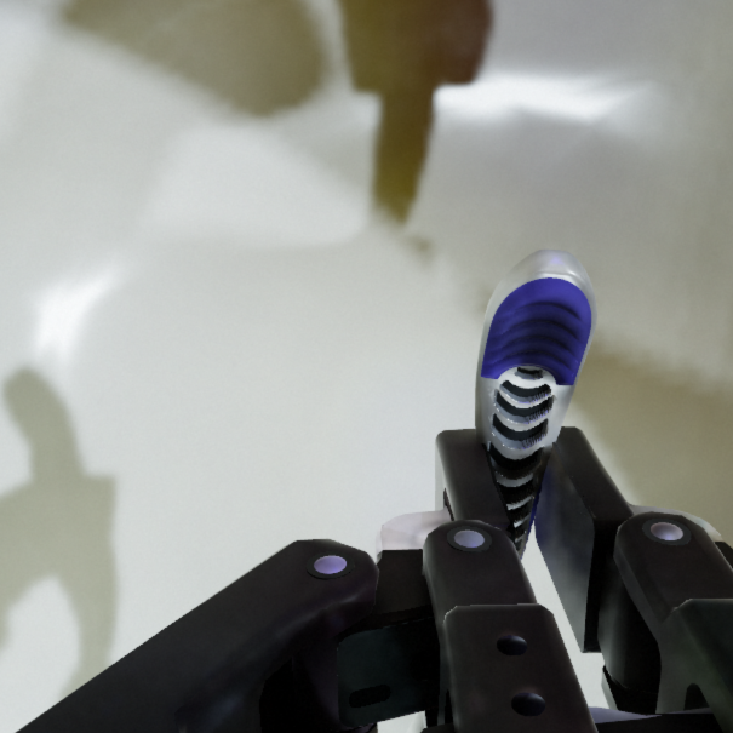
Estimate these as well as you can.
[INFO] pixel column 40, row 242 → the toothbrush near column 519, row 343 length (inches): 4
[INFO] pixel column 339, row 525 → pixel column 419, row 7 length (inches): 5
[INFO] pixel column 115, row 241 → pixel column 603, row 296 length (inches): 4
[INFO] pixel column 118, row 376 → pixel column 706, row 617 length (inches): 6
